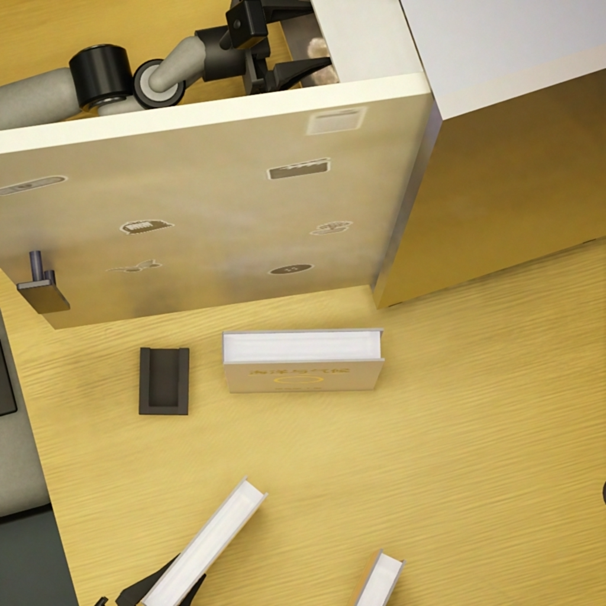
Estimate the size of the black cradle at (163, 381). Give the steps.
True span: about 8.0 cm
Edge pixels: (163, 415), (164, 348)
Apparent span = sqrt((164 - 163)^2 + (415 - 348)^2) = 67 px
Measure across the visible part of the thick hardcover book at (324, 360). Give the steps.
True span: about 16.7 cm
Edge pixels: (222, 362), (384, 359)
Apparent span = sqrt((384 - 222)^2 + (362 - 359)^2) = 162 px
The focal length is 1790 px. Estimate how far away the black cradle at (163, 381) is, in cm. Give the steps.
Distance = focal length * true span / apparent span = 1790 * 8.0 / 67 = 213.7 cm
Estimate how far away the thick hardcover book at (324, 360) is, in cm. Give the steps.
Distance = focal length * true span / apparent span = 1790 * 16.7 / 162 = 184.5 cm
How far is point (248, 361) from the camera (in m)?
1.845
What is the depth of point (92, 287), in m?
1.744
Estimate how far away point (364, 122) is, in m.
1.262
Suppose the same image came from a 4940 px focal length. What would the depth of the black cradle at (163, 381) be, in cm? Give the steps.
Distance = focal length * true span / apparent span = 4940 * 8.0 / 67 = 589.9 cm
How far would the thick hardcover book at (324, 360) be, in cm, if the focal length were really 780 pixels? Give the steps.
Distance = focal length * true span / apparent span = 780 * 16.7 / 162 = 80.4 cm
